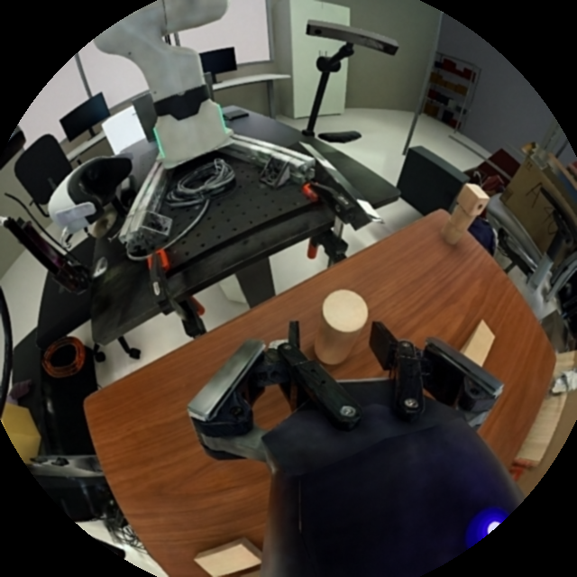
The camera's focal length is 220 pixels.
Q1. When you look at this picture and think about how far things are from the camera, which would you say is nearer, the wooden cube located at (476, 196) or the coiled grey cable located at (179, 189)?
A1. the wooden cube

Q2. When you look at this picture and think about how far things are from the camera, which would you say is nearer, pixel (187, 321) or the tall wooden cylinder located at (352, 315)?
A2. the tall wooden cylinder located at (352, 315)

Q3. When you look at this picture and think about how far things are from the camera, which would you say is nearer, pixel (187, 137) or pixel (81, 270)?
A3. pixel (81, 270)

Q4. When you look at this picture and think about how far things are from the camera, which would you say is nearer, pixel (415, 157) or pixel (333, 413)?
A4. pixel (333, 413)

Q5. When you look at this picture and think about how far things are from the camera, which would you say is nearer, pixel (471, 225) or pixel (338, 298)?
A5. pixel (338, 298)

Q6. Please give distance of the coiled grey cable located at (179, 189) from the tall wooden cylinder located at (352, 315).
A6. 358 millimeters

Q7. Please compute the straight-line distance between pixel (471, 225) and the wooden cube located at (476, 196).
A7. 1571 millimeters

